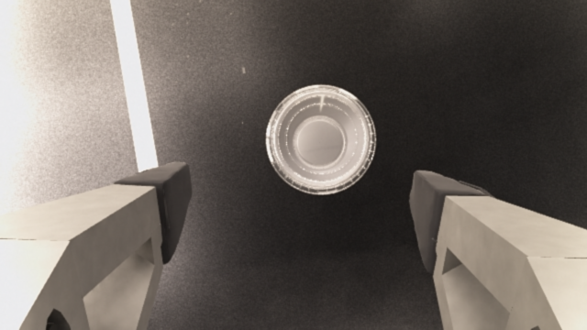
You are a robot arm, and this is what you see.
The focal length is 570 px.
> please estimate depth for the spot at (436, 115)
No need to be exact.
28 centimetres.
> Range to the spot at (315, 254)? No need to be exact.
28 centimetres.
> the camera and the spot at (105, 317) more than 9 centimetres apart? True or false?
True.
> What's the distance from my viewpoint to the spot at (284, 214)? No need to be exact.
28 centimetres.
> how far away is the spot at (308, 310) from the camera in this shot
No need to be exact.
28 centimetres.
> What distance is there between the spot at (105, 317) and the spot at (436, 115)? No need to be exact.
20 centimetres.
